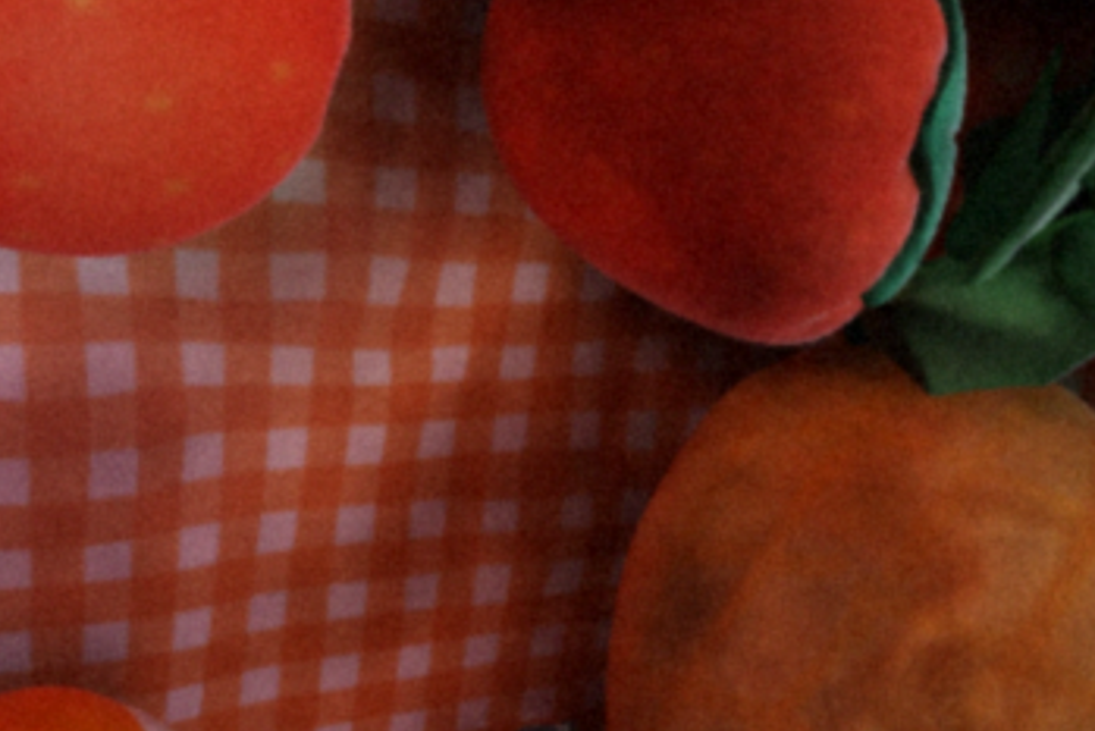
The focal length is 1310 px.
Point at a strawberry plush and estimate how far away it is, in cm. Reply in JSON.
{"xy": [682, 155], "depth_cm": 12.4}
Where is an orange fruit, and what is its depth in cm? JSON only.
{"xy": [927, 610], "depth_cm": 13.5}
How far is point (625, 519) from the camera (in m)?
0.193
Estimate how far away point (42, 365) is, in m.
0.136
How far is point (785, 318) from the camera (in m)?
0.135
